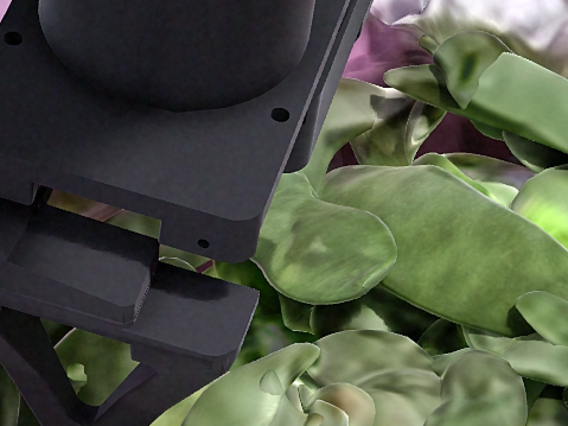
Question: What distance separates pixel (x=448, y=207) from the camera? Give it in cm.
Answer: The depth is 66.9cm.

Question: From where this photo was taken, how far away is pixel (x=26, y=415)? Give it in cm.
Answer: About 63.8cm.

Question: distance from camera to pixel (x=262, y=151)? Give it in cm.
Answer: Close to 54.5cm.

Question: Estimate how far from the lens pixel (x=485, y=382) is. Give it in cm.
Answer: Somewhere near 62.5cm.

